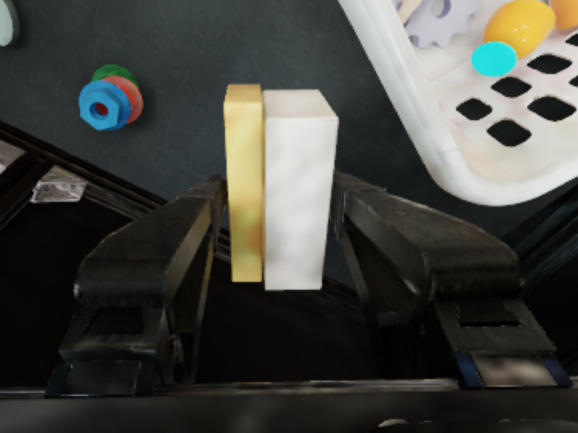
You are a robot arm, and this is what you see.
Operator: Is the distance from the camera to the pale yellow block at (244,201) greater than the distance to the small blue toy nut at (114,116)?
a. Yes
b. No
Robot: b
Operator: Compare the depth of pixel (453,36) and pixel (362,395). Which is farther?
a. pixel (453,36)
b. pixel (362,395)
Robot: a
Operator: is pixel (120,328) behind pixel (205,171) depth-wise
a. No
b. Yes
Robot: a
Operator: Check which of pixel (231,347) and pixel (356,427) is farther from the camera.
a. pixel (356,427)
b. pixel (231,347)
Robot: b
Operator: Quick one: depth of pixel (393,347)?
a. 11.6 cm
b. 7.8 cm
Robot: a
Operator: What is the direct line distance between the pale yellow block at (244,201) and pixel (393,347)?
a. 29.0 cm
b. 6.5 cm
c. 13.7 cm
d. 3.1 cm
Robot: b
